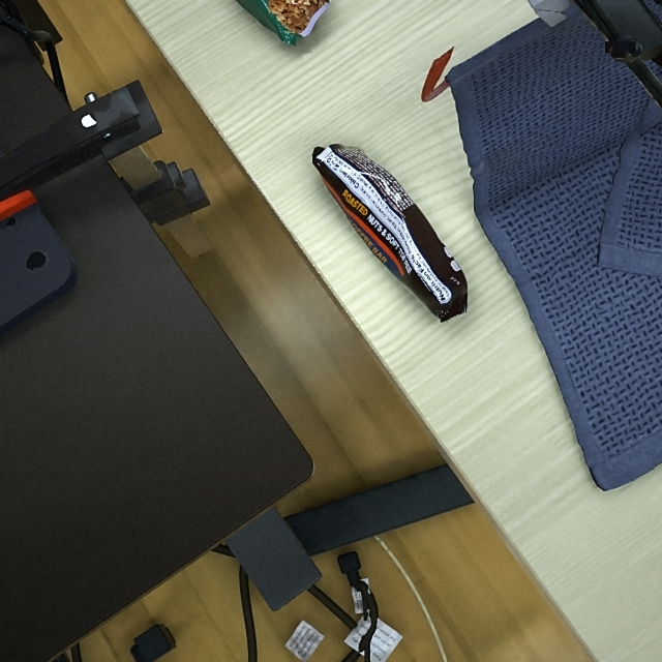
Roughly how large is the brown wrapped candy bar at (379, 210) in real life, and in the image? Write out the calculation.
True size: about 12.3 cm
Endpoints: (329, 144), (460, 314)
Apparent size = sqrt((460 - 329)^2 + (314 - 144)^2) = 215 px
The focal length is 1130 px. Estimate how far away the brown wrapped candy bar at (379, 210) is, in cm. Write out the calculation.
Distance from the camera = focal length * true size / apparent size = 1130 * 12.3 / 215 = 64.6 cm
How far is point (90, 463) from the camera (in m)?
0.55
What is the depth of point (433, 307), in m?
0.63
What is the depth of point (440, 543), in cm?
130.8
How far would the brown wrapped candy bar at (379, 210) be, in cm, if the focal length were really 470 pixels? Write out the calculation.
Distance from the camera = focal length * true size / apparent size = 470 * 12.3 / 215 = 26.9 cm
